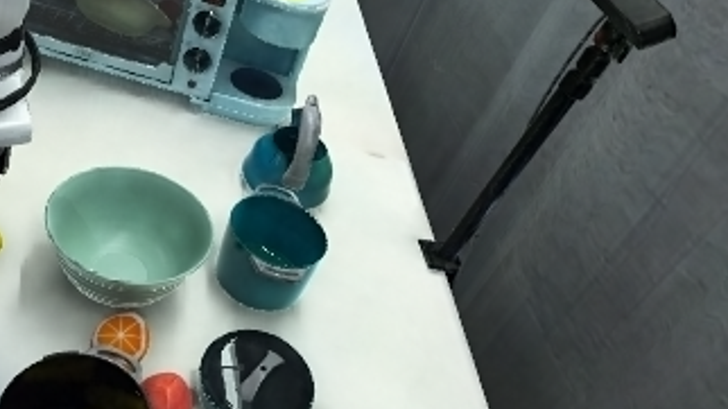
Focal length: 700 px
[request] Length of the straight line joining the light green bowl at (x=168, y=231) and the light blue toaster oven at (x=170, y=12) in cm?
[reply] 32.2
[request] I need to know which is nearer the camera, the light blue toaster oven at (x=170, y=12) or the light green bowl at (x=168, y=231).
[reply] light green bowl
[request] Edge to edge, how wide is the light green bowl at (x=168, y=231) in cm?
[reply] 15.9
